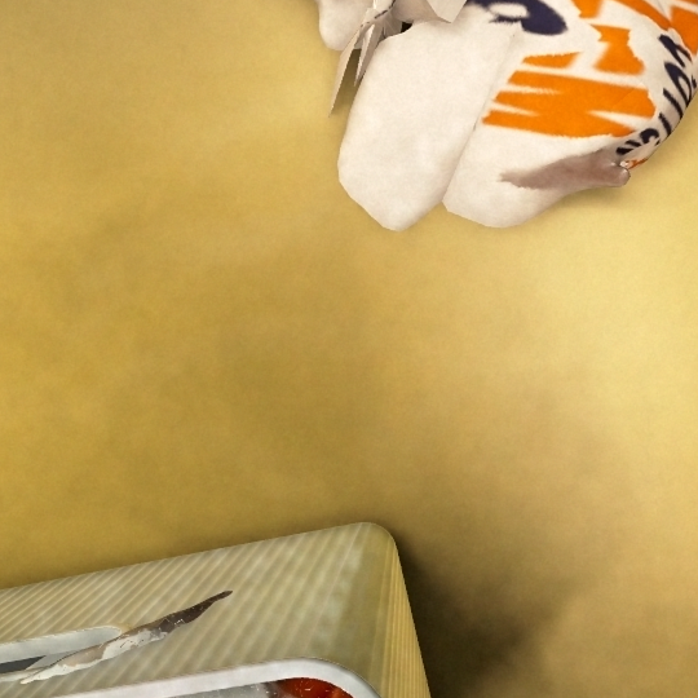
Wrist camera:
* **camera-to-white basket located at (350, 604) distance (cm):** 32
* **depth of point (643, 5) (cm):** 35
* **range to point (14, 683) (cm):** 31
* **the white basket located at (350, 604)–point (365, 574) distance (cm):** 3
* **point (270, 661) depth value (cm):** 27
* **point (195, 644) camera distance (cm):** 31
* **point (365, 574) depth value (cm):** 36
